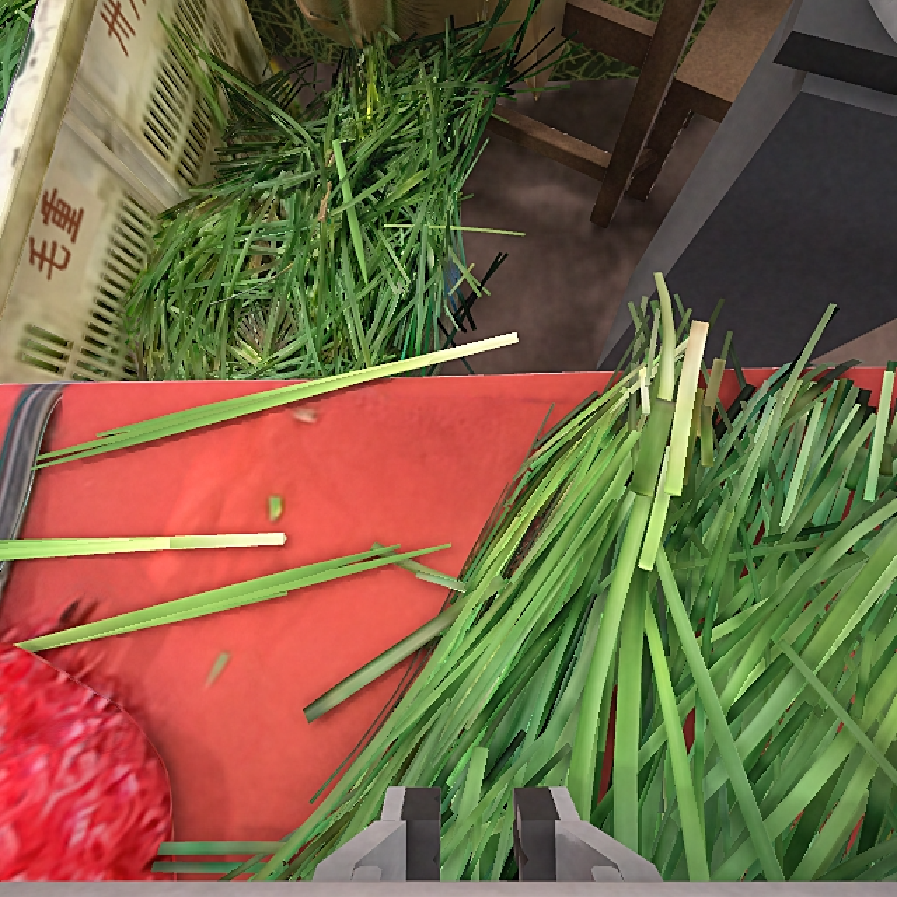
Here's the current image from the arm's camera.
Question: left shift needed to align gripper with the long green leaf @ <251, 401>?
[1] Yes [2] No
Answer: [1] Yes

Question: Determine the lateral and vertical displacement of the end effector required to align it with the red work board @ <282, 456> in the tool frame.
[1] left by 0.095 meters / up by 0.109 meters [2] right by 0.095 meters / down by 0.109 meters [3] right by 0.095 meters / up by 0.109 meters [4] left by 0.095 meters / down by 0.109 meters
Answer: [1] left by 0.095 meters / up by 0.109 meters

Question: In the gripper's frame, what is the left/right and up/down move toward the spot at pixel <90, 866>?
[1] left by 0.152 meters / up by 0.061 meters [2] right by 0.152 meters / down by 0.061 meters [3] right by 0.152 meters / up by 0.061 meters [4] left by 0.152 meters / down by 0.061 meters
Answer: [4] left by 0.152 meters / down by 0.061 meters

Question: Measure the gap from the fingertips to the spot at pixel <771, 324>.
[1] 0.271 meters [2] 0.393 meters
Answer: [2] 0.393 meters

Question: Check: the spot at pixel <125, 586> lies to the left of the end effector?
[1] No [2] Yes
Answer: [2] Yes

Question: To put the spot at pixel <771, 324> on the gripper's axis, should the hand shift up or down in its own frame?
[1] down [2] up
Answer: [2] up

